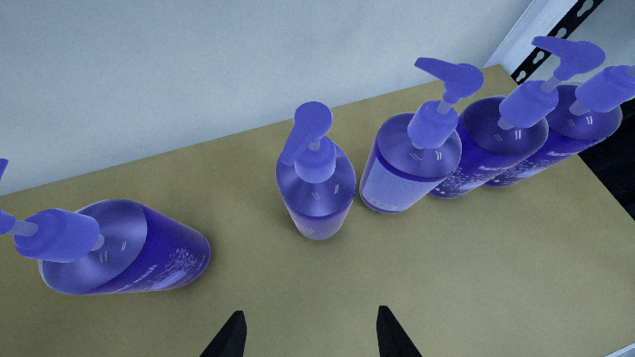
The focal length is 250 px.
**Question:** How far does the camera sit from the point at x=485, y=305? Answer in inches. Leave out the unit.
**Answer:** 10.9

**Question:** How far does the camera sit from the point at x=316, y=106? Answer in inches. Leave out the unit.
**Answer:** 5.3

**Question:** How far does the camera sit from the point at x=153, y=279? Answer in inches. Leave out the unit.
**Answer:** 8.4

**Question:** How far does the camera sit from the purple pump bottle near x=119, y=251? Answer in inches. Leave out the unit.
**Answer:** 6.7

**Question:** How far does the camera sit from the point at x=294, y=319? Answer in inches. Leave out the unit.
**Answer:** 10.8

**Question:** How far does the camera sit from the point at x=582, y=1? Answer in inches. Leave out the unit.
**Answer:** 12.2

